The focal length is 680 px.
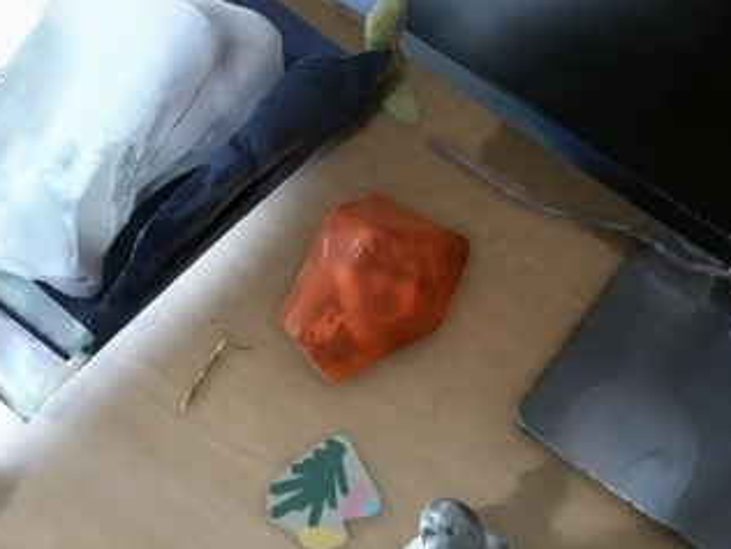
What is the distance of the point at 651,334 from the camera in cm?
46.2

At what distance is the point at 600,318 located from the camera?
0.472 m

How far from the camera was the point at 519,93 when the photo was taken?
1.134ft

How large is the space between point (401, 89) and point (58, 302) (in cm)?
32.1

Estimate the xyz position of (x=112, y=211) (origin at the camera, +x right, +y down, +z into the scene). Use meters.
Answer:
(-0.162, -0.035, 0.480)

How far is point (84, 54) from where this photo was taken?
0.506m

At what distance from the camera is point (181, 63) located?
1.508 ft

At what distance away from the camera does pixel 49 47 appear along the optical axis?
0.540 m

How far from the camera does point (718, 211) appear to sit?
29.5cm

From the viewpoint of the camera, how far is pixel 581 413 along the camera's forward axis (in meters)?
0.435

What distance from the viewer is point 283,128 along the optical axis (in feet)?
1.689

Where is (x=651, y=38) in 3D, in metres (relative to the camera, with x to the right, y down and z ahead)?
(0.114, -0.089, 0.275)

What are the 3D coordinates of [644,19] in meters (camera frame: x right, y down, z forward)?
(0.110, -0.095, 0.273)
